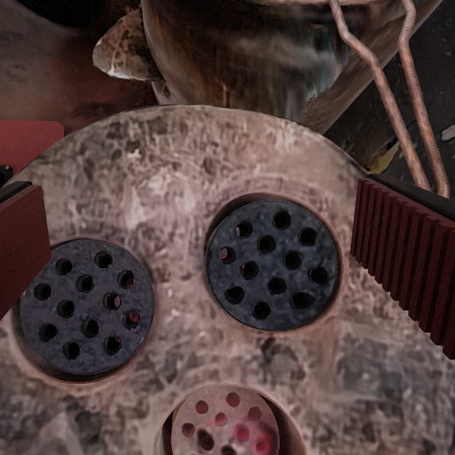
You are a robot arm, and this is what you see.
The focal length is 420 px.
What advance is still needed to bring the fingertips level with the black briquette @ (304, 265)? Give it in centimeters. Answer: Looks like 17.3 cm.
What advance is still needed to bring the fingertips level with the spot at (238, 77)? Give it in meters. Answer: Close to 0.369 m.
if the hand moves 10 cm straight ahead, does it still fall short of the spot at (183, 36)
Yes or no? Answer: Yes.
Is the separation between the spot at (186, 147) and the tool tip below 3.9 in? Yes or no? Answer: No.
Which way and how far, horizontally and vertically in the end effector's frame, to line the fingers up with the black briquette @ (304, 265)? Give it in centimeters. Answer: Shift 8.5 cm to the right and 9.6 cm down.
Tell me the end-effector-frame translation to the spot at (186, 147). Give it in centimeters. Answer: The hand-frame displacement from the fingertips to the spot at (186, 147) is 0.6 cm to the left, 1.2 cm down and 21.1 cm forward.
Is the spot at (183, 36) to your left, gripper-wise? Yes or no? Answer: Yes.
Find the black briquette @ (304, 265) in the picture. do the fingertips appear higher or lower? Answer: The fingertips are higher in the picture.
